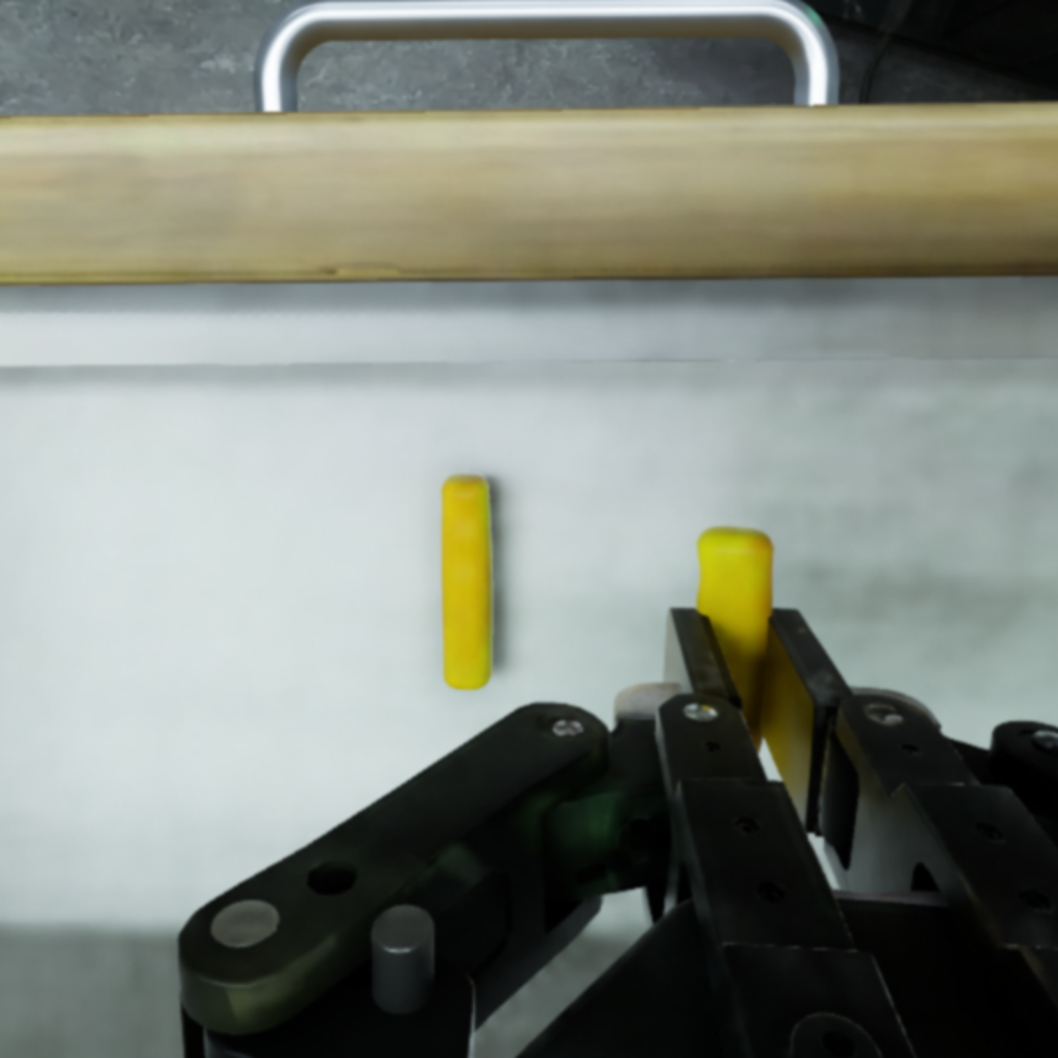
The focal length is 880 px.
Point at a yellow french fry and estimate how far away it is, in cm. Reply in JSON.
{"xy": [458, 548], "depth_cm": 21.8}
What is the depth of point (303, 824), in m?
0.247
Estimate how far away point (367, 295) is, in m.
0.128
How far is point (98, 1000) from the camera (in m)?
0.259
